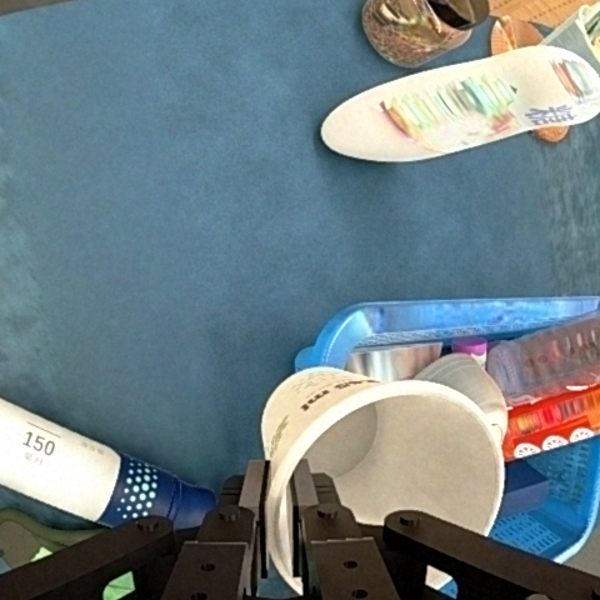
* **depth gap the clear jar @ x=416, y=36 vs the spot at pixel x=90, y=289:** 6.1 cm
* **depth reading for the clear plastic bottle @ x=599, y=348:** 32.3 cm
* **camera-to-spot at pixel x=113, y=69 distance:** 29.3 cm
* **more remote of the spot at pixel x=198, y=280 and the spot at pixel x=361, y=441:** The spot at pixel x=198, y=280
